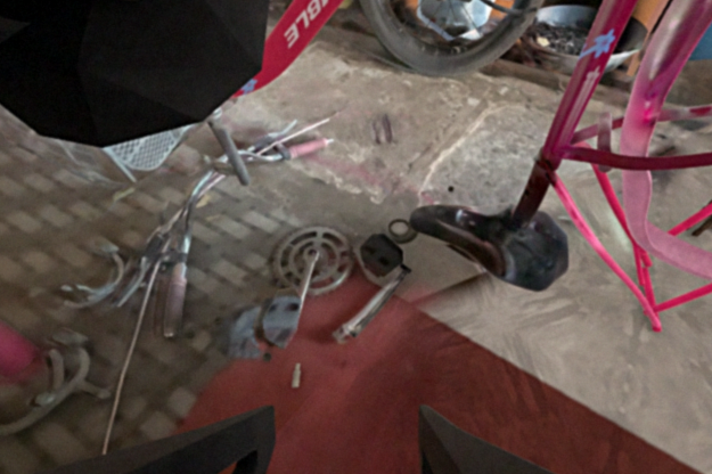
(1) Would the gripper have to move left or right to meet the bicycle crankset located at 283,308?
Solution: Left.
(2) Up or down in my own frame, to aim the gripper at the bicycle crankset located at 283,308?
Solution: Down.
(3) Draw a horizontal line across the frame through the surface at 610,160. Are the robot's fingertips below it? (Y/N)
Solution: Y.
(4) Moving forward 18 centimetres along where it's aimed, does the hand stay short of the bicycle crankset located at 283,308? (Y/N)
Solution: Y.
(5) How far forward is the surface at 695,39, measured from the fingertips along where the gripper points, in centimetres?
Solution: About 18.9 centimetres.
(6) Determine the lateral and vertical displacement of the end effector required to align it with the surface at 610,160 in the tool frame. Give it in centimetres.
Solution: Right 24.4 centimetres, then up 12.5 centimetres.
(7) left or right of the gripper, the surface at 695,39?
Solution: Right.
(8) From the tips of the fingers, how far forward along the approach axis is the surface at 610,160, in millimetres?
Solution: About 265 millimetres.
